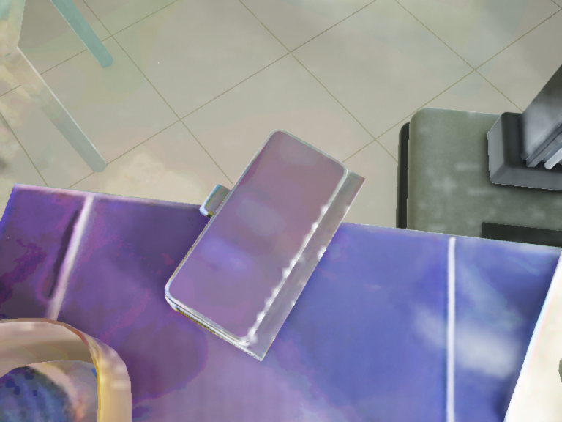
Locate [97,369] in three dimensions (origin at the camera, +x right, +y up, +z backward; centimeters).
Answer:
(-10.3, -8.9, -26.9)

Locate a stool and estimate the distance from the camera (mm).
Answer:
(58, 117), 1050 mm

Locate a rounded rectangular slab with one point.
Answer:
(218, 278)

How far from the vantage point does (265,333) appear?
0.353 m

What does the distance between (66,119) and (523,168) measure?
96.8 cm

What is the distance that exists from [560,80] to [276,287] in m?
0.724

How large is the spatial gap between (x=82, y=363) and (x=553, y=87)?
0.863m

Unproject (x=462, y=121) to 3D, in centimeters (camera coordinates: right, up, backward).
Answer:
(40.6, 20.0, -107.3)

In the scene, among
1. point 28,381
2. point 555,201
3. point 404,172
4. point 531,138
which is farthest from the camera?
point 404,172

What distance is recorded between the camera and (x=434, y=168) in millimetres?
1028

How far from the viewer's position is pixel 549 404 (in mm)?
335

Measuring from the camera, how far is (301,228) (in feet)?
1.223

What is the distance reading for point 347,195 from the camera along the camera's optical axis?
39.6 centimetres

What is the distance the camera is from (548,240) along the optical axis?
0.958m

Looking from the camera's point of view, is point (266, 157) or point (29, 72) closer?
point (266, 157)

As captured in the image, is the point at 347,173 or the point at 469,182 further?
the point at 469,182

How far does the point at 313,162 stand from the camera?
0.393 meters

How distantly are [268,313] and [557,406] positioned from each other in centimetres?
21.2

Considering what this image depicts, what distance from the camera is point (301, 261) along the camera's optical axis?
374 mm
